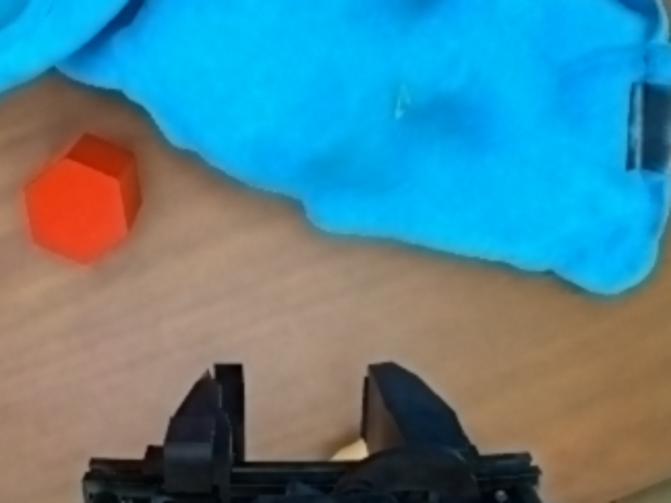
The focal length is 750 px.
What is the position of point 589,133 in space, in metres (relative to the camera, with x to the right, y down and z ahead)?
(0.083, -0.038, 0.230)

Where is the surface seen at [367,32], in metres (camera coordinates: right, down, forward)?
(0.008, -0.054, 0.179)

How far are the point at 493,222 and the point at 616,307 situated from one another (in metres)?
0.07

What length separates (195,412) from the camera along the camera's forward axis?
16.0cm

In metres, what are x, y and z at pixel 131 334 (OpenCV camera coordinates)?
(-0.073, 0.030, 0.259)

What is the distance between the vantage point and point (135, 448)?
0.28m

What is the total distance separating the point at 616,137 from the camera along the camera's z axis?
0.757 ft

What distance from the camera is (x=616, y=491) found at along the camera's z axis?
1.029ft

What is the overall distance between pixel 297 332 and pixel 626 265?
0.395 feet

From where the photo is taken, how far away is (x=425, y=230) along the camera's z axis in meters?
0.22

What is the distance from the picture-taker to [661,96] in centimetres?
21.8

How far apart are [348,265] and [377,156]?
6.7cm

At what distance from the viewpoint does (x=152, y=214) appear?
0.788ft

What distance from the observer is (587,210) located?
0.24 m

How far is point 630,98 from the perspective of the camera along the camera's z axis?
0.22 metres
